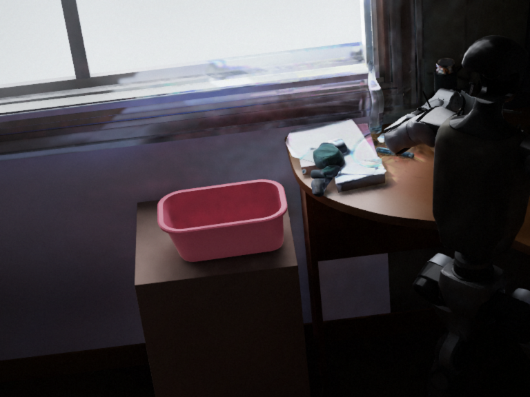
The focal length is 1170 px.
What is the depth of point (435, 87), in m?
3.11
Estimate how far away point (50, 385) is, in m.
3.59
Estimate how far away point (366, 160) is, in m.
3.03
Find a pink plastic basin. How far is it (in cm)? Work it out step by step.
Pixel: (228, 206)
Endpoints: (162, 229), (286, 212)
Size in the image = √((286 - 162)² + (229 - 212)²) = 125 px
True size ≈ 31.6 cm
Depth = focal length × true size / size in the image = 1170 × 31.6 / 125 = 295.8 cm
